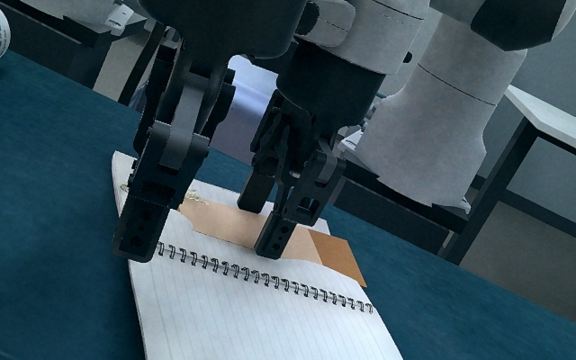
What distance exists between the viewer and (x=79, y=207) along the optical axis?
59.8 centimetres

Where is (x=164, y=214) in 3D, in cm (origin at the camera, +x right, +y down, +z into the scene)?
(-6.2, 1.7, 41.2)

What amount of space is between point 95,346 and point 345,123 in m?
0.255

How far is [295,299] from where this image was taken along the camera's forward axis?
0.602m

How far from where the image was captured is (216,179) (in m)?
0.777

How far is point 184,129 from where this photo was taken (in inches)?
13.54

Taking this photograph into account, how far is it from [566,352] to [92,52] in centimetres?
66.9

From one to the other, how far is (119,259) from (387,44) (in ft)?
0.791

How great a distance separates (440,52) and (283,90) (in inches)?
15.86

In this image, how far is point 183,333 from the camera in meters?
0.490

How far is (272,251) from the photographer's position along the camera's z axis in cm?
63.4

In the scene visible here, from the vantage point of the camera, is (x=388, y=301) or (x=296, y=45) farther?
(x=388, y=301)

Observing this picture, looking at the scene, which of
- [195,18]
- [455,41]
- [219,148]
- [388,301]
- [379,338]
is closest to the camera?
[195,18]

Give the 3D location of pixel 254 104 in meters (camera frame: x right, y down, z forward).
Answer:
(-0.042, -0.094, 1.021)

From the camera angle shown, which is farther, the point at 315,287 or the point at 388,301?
the point at 388,301

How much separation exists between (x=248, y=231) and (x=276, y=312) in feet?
0.366

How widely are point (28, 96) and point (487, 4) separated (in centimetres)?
41.2

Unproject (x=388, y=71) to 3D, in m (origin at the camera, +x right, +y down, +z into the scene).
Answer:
(0.074, -0.080, 0.599)

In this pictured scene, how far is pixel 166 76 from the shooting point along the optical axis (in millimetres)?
371

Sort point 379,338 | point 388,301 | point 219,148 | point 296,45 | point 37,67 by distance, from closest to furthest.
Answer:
1. point 296,45
2. point 379,338
3. point 388,301
4. point 37,67
5. point 219,148

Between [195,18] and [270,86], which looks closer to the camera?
[195,18]

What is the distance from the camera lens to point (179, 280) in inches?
21.66

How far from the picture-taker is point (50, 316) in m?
0.463
